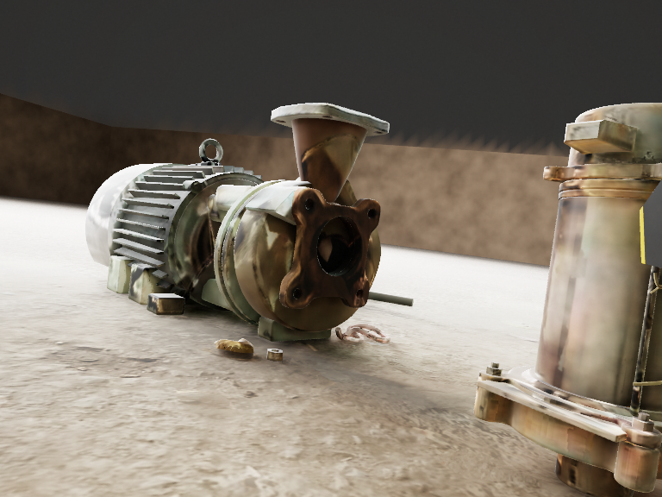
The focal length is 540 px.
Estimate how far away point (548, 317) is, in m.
0.425
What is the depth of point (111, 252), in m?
1.059
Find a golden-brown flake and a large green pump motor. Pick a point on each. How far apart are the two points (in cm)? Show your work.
Golden-brown flake: pixel (234, 345), depth ~ 66.4 cm
Large green pump motor: pixel (313, 265), depth ~ 73.8 cm
Offset in the image plane ~ 13.5 cm
Depth offset = 73.8 - 66.4 = 7.4 cm
Total distance = sqrt(offset in the image plane**2 + depth offset**2) = sqrt(13.5**2 + 7.4**2) = 15.4 cm
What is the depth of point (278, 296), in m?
0.751
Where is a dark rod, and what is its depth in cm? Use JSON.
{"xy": [386, 299], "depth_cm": 138.3}
